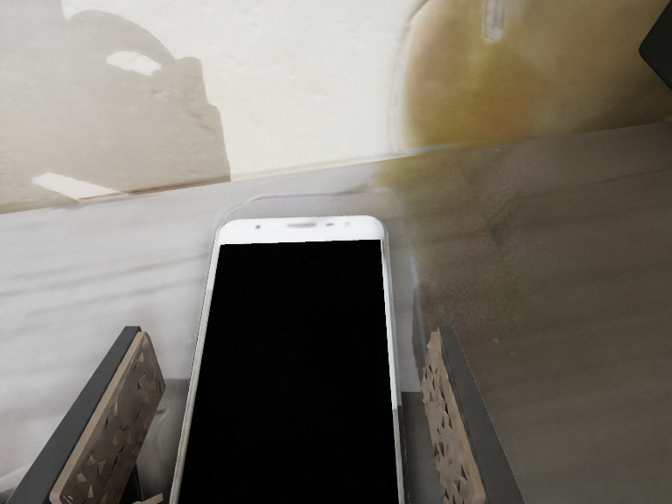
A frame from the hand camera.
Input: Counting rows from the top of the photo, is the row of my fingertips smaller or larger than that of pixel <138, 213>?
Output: Larger.
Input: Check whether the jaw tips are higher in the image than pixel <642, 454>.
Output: Yes.
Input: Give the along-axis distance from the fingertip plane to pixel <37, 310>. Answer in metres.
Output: 0.050 metres.
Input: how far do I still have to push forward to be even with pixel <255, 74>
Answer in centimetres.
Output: 18.7 centimetres.
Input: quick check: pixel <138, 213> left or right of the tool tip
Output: Left.
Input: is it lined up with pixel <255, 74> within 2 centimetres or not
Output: No.
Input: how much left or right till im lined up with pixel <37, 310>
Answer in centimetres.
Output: Left 11.5 centimetres.
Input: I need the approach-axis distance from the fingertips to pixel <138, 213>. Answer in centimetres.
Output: 9.7 centimetres.
